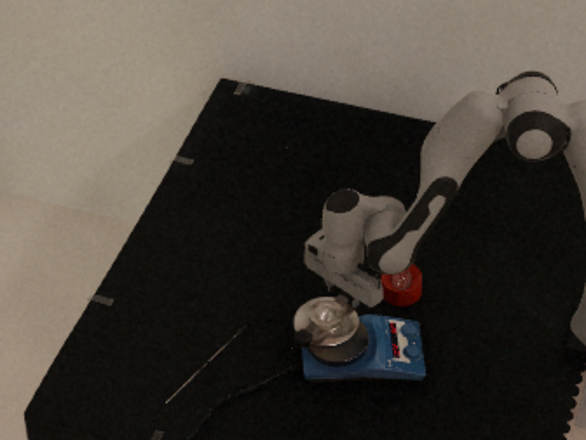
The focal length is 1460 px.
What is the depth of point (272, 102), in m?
3.872
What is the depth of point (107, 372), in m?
3.310
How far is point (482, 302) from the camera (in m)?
3.383
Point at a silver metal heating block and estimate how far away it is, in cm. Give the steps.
Location: (337, 315)
Edge pixels: (317, 298), (332, 347)
Span in pixels = √((332 − 317)² + (347 − 298)²) = 51 px
Physical span ≈ 11.9 cm
Distance from the camera = focal length × physical span / span in pixels = 1460 × 11.9 / 51 = 340.7 cm
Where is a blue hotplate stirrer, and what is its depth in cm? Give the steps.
Location: (395, 348)
Edge pixels: (293, 349), (422, 346)
Span in pixels = √((422 − 293)² + (349 − 346)²) = 129 px
Physical span ≈ 28.8 cm
Distance from the camera = focal length × physical span / span in pixels = 1460 × 28.8 / 129 = 326.0 cm
